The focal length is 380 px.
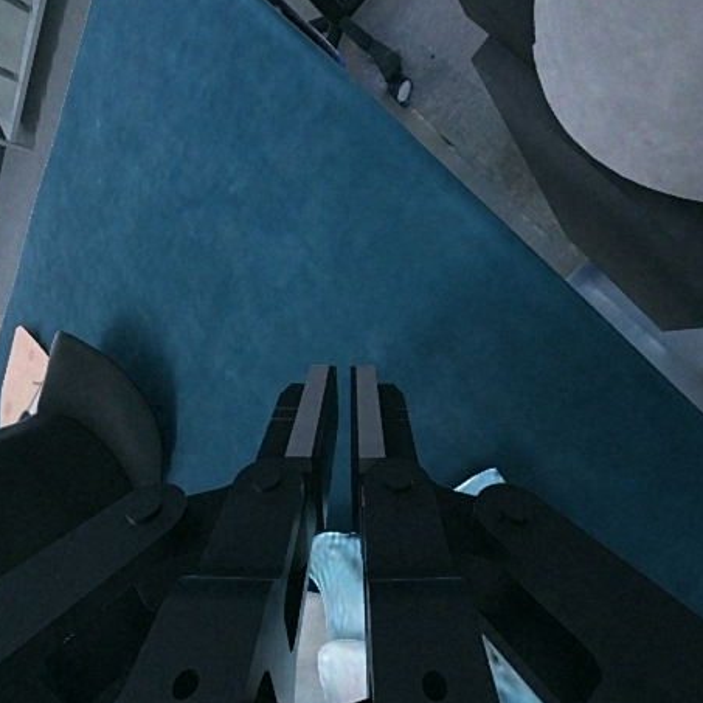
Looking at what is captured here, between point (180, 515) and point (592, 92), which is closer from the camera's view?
point (180, 515)

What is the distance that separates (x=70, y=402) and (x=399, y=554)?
333mm

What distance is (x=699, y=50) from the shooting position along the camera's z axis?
2.70 inches

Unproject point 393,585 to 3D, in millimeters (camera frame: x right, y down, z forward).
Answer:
(5, 29, 46)

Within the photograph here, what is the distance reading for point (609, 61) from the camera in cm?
8.6

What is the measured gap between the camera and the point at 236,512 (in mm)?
61

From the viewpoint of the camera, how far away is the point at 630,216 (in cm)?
14.1

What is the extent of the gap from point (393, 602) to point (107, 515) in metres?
0.05

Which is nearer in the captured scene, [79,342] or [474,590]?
[474,590]

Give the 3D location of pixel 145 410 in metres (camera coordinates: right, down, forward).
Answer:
(-0.142, 0.041, 0.267)

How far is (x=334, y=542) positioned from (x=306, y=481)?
11.1cm

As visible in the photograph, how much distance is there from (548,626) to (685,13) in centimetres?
10.7

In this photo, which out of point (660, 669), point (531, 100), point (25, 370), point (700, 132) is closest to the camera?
point (660, 669)

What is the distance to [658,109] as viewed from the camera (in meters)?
0.09

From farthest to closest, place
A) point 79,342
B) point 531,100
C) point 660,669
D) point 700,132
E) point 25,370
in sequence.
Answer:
point 25,370 > point 79,342 > point 531,100 > point 700,132 > point 660,669

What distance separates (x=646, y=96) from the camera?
0.280ft

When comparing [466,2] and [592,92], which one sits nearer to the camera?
[592,92]

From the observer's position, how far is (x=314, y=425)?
81 mm

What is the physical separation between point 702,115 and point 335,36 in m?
1.22

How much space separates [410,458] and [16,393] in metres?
0.56

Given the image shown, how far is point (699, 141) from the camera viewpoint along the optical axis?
0.284ft

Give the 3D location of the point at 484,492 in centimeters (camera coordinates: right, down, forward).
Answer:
(2.3, 2.4, 6.4)

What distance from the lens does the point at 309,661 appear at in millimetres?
190
